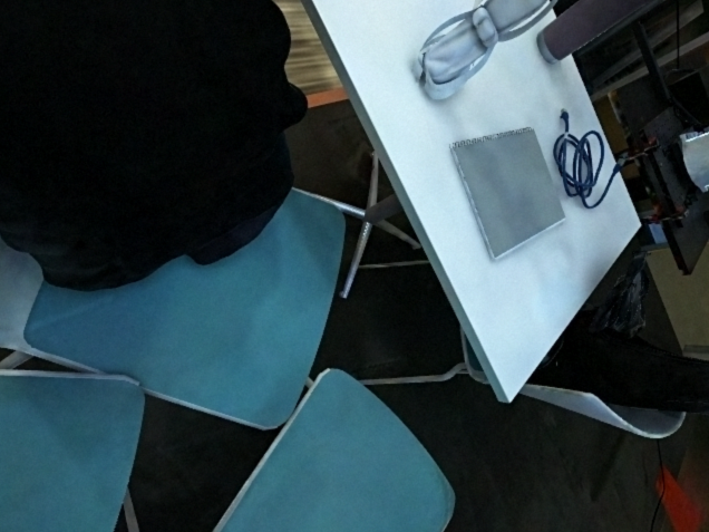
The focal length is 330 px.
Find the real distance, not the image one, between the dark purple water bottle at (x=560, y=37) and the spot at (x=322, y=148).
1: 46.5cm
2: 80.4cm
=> 2
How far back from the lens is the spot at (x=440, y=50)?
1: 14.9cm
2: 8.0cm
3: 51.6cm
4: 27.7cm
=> 3
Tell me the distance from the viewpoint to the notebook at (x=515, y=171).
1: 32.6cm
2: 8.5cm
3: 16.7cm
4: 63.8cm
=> 4
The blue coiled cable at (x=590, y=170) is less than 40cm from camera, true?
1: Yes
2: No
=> 2
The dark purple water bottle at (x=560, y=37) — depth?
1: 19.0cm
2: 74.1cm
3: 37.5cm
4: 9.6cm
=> 2
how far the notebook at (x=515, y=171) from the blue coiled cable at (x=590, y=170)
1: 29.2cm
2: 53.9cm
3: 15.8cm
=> 1
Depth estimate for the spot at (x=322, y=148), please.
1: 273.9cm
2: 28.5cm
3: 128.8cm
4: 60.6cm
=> 3
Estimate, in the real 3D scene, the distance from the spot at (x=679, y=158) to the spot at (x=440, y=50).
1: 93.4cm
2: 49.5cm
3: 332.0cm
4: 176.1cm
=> 1
